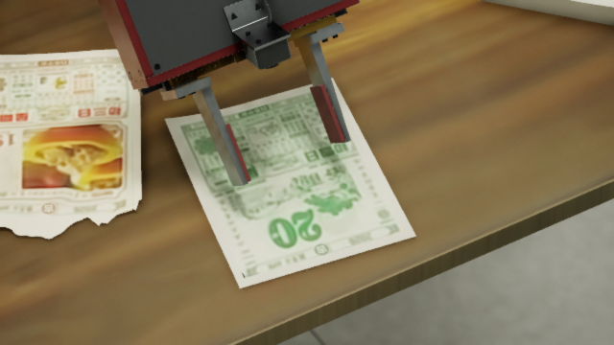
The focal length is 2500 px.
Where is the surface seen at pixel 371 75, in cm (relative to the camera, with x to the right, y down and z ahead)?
(4.6, -7.0, 178.4)

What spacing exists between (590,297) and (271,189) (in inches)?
37.26

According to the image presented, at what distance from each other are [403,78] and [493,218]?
0.144m

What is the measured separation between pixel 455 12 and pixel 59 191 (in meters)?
0.326

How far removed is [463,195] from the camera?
5.602 feet

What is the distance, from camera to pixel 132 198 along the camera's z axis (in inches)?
67.14

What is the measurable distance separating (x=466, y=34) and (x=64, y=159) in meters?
0.308

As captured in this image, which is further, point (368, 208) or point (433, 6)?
point (433, 6)

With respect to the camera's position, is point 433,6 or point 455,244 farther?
point 433,6

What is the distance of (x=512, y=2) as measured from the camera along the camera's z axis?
182.5cm

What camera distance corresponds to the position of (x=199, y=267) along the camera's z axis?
5.472 feet

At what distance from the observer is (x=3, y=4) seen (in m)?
1.838

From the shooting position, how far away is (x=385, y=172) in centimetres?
172.2

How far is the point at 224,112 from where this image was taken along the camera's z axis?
1.760 metres

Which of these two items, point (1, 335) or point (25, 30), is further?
point (25, 30)

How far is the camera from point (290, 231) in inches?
66.35

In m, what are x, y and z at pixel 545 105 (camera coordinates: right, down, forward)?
(0.168, -0.047, 1.762)

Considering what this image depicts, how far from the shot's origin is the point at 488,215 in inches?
66.73

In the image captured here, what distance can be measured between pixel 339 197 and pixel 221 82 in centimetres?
13.9

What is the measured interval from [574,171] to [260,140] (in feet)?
0.717

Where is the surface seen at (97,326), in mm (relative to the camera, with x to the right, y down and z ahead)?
(-137, 101, 1636)
